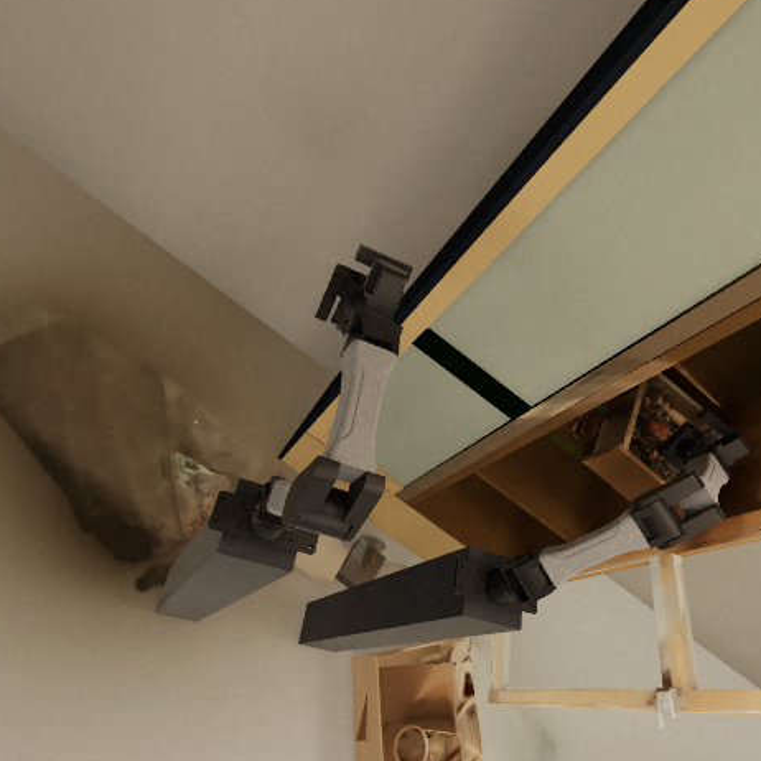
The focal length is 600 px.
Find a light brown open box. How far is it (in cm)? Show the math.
Location: (432, 679)
Endpoints: (352, 705), (475, 701)
Size in the image = sqrt((475 - 352)^2 + (705 - 701)^2) = 123 px
Actual size: about 43.2 cm
Distance = focal length * actual size / size in the image = 600 * 43.2 / 123 = 210.7 cm
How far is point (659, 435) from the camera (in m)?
1.583
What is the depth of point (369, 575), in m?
2.245
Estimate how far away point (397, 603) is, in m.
1.484
